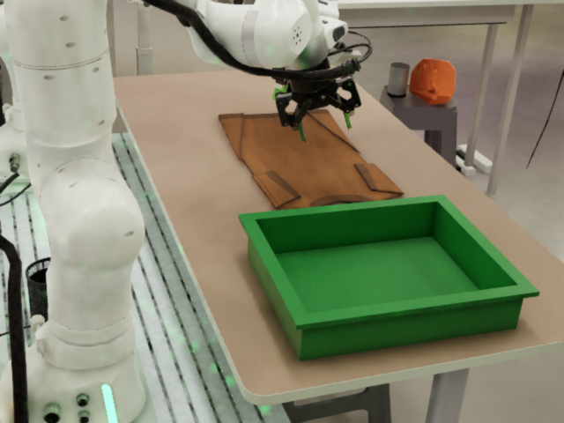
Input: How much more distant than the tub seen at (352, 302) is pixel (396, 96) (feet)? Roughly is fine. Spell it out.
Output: Seven feet.
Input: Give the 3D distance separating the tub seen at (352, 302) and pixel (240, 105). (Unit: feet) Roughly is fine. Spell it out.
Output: Three feet.
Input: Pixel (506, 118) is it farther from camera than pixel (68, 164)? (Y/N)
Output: Y.
